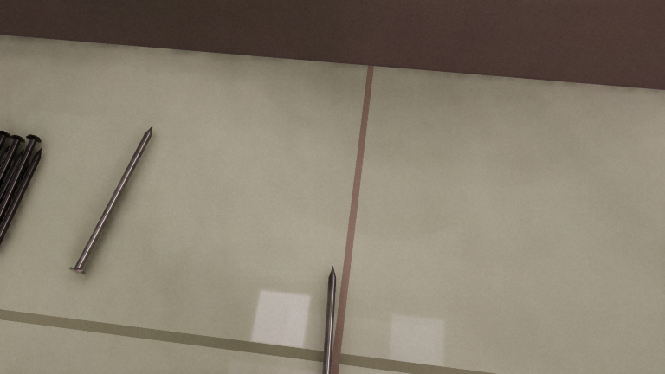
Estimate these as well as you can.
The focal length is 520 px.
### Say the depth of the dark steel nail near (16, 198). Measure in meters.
0.229 meters

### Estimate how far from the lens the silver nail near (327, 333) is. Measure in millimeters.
199 millimeters

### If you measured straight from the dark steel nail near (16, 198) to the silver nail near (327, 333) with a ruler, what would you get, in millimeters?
149 millimeters

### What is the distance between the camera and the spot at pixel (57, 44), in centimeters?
27.5 centimeters

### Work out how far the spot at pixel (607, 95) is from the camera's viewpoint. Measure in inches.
9.9 inches

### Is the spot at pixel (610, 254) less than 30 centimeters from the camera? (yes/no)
Yes

